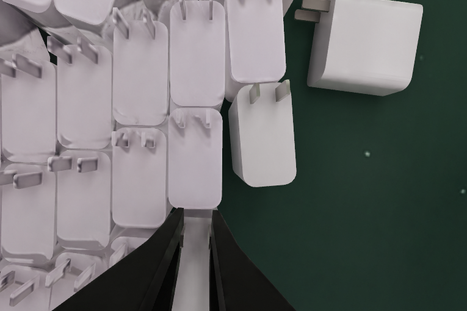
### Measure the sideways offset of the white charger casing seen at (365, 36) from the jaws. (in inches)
Right by 3.7 inches.

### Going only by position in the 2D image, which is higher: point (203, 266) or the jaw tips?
The jaw tips.

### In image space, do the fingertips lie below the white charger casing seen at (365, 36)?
Yes.

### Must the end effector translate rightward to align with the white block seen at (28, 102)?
No.

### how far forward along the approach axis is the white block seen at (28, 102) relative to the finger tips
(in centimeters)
~2.8 centimeters.

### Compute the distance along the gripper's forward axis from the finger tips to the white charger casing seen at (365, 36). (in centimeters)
~7.4 centimeters.

